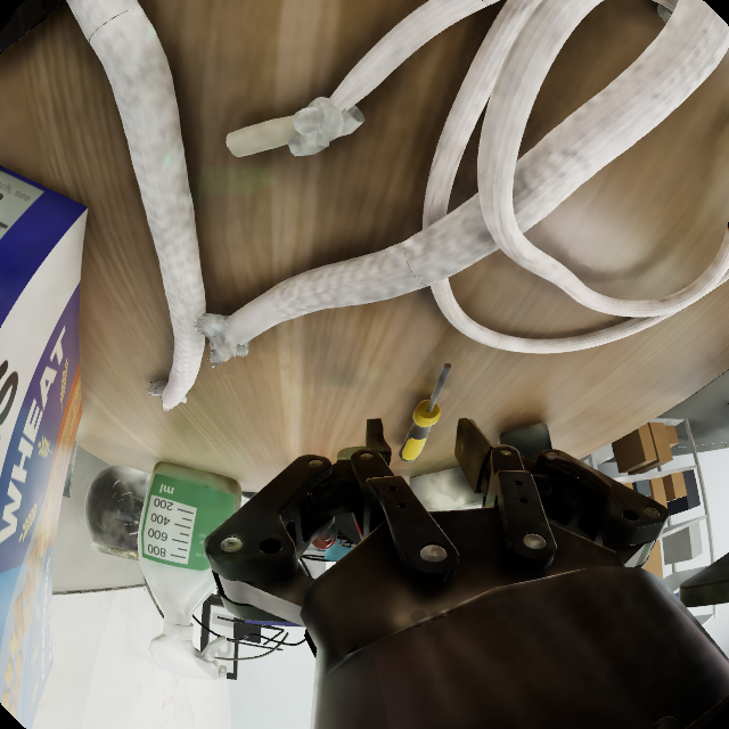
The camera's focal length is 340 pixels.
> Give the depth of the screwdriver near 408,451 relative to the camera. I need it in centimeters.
21.6 cm
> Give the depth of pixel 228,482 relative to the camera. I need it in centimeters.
36.6 cm
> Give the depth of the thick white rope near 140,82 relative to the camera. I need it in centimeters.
4.0 cm
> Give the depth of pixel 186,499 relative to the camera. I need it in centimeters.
32.2 cm
